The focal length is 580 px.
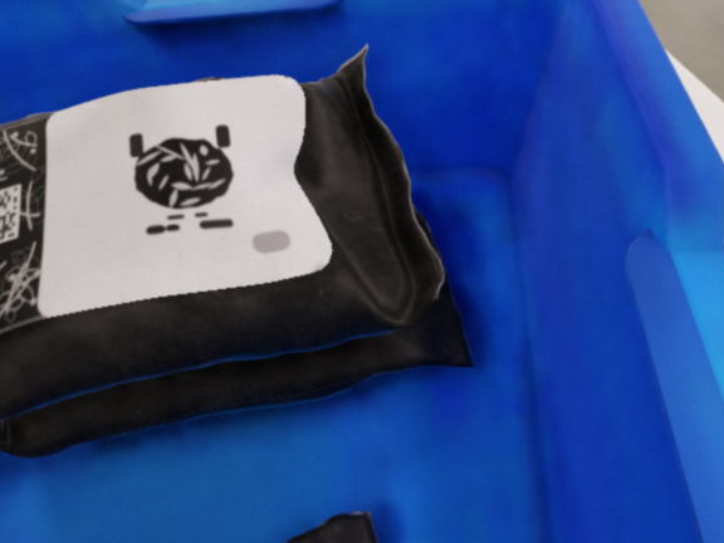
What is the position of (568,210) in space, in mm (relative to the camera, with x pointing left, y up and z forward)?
(-53, 16, 149)

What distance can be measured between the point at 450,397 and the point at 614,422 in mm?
59

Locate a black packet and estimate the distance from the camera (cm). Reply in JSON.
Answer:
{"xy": [153, 264], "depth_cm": 12.2}

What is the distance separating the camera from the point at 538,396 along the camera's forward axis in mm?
158

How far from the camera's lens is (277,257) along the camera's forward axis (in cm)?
12.9

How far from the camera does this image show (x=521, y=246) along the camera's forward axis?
0.626 ft

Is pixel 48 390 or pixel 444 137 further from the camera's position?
pixel 444 137

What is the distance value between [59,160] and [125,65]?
9.2cm

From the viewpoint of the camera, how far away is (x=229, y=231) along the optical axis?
0.13 m

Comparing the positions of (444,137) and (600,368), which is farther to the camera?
(444,137)

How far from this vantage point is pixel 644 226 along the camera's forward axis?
111mm

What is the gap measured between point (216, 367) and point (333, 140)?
0.214 feet

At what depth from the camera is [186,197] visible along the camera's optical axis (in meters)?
0.13

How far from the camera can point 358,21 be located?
0.636 ft

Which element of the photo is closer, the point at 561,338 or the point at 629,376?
the point at 629,376

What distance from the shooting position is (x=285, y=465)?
16.0 cm

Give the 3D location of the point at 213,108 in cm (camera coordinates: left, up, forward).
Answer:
(3.6, 3.9, 14.1)

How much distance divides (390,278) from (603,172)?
54 millimetres
